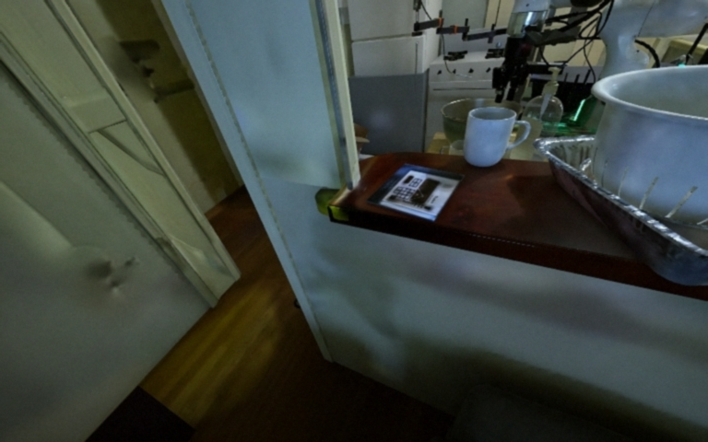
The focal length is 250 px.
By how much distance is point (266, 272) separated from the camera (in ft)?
5.974

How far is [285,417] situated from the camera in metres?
1.132

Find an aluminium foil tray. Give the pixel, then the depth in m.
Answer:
(609, 211), 0.337 m

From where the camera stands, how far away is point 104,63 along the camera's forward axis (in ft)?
3.219

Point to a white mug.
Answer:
[480,122]

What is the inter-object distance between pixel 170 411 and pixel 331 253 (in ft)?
4.130

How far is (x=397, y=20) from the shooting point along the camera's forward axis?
220.9cm

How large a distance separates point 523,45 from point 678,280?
2.338ft

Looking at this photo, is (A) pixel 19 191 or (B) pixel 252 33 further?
(A) pixel 19 191

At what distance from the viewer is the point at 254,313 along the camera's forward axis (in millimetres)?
1566

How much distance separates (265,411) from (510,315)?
117.8 centimetres

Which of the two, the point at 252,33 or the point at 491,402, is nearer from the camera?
the point at 252,33

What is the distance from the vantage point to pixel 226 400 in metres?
1.214

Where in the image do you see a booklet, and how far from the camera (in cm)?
(414, 190), 48.3 cm

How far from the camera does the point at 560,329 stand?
0.511 m

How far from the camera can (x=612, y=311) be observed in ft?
1.433

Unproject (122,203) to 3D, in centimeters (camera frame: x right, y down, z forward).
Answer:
(-101.4, -7.9, 110.2)

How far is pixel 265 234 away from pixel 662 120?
2189 millimetres

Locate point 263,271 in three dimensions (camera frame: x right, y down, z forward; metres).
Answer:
(-0.660, 0.365, 1.832)

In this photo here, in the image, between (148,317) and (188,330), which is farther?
(188,330)
